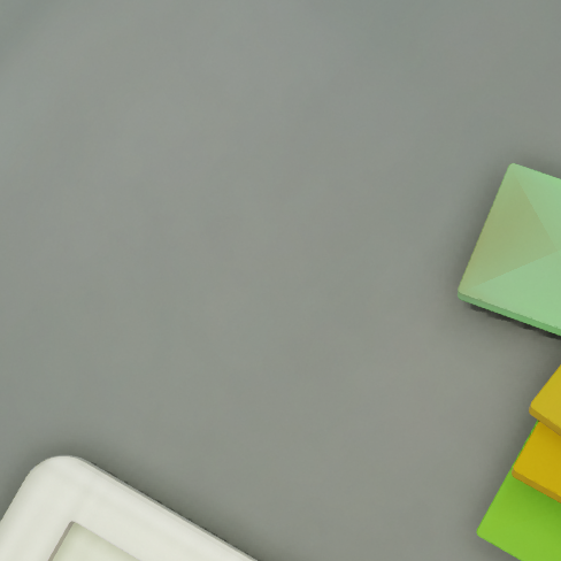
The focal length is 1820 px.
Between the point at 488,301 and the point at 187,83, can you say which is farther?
the point at 187,83

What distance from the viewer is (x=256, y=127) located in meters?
0.329

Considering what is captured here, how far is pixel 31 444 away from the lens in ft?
1.067

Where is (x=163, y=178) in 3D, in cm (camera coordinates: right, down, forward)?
(-2.1, -1.8, 33.0)

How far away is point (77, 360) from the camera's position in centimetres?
32.7

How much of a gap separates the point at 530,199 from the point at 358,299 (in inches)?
1.37

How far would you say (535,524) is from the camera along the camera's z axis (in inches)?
12.04

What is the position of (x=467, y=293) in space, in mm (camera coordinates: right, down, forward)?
(31, 2, 307)

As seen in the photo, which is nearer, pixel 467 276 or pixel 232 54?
pixel 467 276

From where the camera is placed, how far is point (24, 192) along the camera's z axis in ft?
1.093

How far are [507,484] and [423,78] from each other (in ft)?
0.242

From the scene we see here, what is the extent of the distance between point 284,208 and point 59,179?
4.2 cm

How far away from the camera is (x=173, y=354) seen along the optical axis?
0.324 meters

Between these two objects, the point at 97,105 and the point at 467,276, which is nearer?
the point at 467,276

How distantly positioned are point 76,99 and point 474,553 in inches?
4.29

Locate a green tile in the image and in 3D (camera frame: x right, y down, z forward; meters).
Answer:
(553,246), at (0.046, -0.006, 0.310)

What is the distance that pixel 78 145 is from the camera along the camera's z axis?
333 mm

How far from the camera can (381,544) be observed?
1.027 feet
